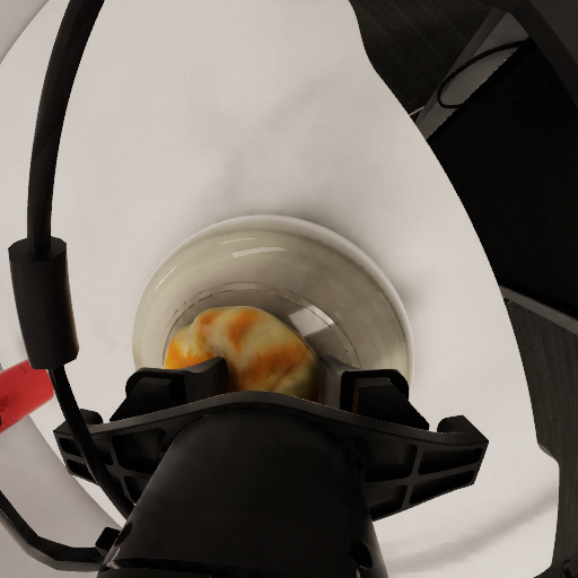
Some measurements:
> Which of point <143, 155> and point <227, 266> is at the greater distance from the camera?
Point <143, 155>.
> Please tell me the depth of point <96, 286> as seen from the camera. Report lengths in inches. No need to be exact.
Roughly 9 inches.
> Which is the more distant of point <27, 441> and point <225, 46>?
Point <27, 441>.
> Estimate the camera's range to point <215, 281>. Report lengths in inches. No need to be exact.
Roughly 7 inches.
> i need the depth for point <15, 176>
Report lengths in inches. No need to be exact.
Roughly 9 inches.
